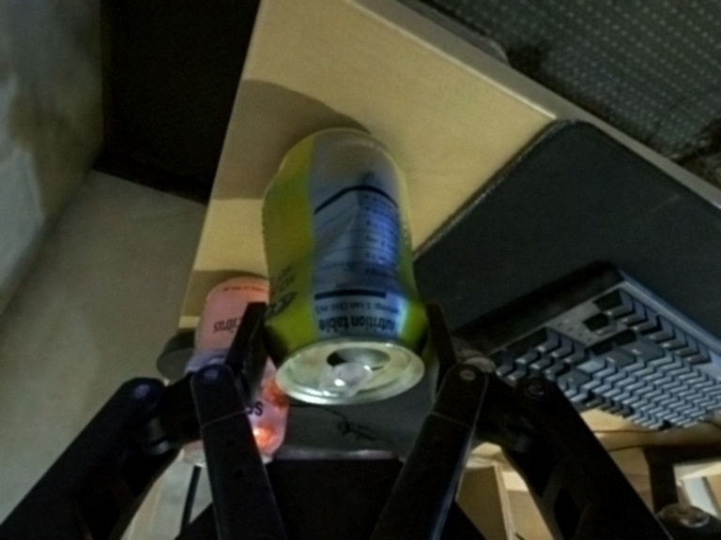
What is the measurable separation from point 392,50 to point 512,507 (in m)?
1.147

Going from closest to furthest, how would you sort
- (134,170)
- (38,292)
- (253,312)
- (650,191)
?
(253,312)
(650,191)
(38,292)
(134,170)

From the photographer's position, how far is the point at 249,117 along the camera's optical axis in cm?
19.2

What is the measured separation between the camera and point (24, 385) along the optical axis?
0.730 meters

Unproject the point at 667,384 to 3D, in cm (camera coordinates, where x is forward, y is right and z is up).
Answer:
(38.4, 29.8, -11.2)

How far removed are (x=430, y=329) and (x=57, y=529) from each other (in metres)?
0.112

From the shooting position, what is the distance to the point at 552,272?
0.935 ft

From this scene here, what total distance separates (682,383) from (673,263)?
186mm

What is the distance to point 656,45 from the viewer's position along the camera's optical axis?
902mm

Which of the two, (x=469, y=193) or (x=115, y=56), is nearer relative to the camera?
(x=469, y=193)

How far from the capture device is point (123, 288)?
2.963 feet

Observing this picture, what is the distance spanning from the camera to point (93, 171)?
1028 mm

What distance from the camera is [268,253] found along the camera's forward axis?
0.553 ft

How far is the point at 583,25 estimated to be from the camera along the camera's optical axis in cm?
87.0

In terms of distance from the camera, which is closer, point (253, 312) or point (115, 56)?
point (253, 312)

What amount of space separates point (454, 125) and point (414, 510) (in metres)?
0.170

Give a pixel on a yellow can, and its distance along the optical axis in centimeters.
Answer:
(337, 239), 13.8 centimeters

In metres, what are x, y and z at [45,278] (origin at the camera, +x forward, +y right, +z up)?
(0.841, -0.669, -0.019)
